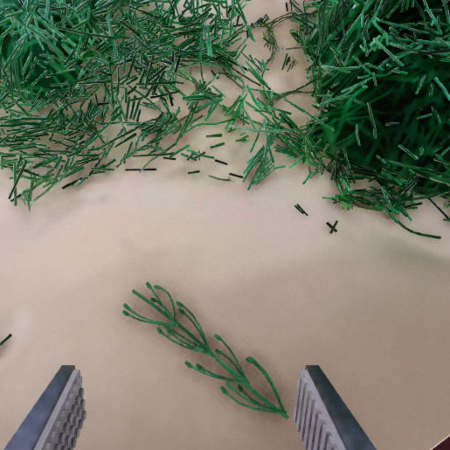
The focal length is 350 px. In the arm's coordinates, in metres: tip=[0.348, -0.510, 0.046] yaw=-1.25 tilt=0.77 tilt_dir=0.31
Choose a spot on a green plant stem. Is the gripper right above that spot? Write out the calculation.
Green plant stem: at (242, 379)
Spot straight below the gripper: (189, 388)
Gap right in the picture ≈ 0.029 m
Gap up in the picture ≈ 0.004 m
Picture right, in the arm's axes = (cos(yaw), sin(yaw)) = (cos(-1.25), sin(-1.25)) = (0.315, -0.949)
Picture up, in the arm's axes = (-sin(yaw), cos(yaw)) = (0.949, 0.315)
Move = gap right × picture right + gap up × picture up = 0.029 × (0.315, -0.949) + 0.004 × (0.949, 0.315) = (0.013, -0.026) m
Target = tip + move = (0.348, -0.510) + (0.013, -0.026) = (0.361, -0.536) m
Distance to move = √(0.013² + (-0.026)²) = 0.029 m
Lined up (within 0.02 m)? 0.029 ≥ 0.02, so no
